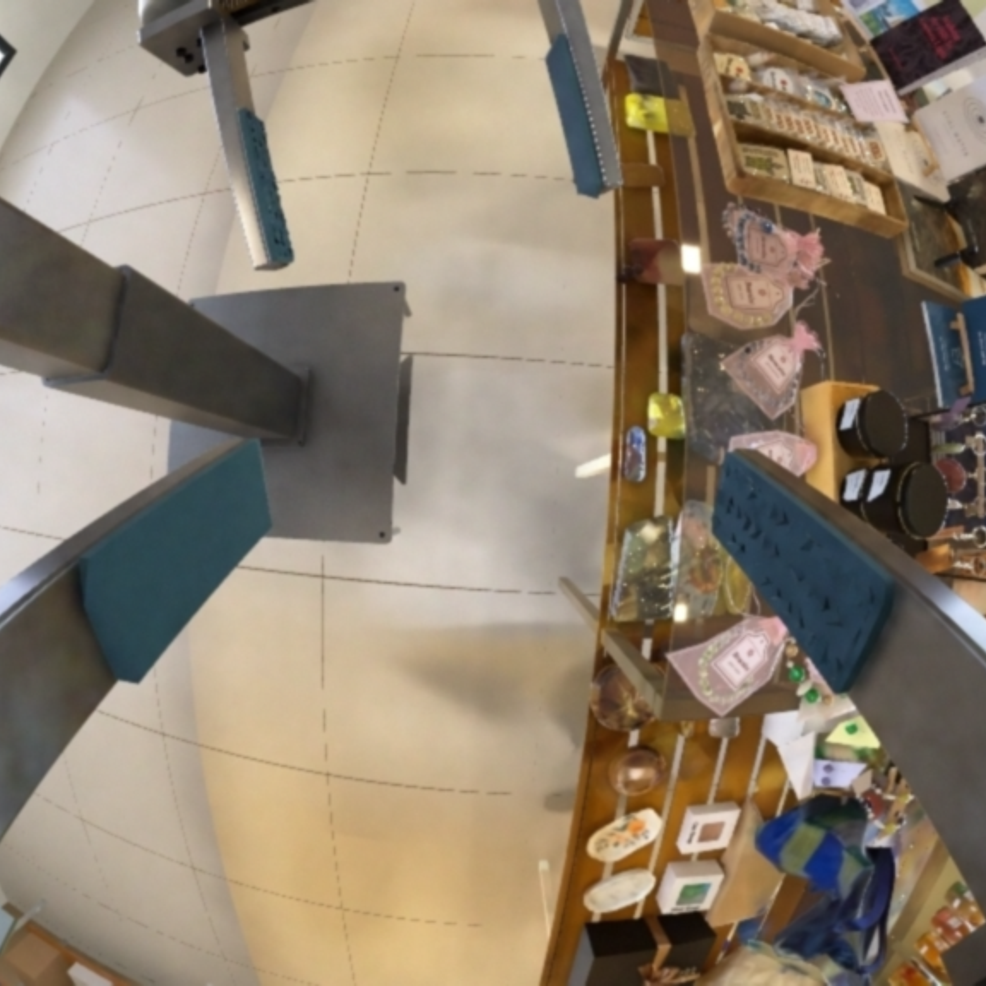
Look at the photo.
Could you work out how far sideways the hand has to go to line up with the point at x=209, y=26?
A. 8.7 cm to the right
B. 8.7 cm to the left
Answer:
B.
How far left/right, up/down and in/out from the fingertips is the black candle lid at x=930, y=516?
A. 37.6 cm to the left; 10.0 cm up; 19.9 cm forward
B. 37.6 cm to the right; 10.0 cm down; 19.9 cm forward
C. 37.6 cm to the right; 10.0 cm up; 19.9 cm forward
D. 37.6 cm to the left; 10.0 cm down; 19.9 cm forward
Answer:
B.
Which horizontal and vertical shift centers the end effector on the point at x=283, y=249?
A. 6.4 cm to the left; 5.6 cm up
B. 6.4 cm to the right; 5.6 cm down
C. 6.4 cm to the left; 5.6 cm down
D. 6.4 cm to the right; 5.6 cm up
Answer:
A.
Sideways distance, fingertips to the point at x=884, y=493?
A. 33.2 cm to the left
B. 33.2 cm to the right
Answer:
B.
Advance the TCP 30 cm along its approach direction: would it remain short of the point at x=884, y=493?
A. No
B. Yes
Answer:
A.
